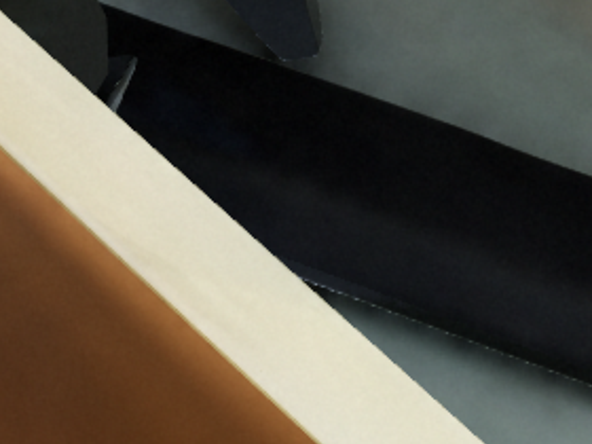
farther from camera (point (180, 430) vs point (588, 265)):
Point (588, 265).
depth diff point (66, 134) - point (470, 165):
-234 mm.
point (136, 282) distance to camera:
394 mm.
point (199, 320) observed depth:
389 mm.
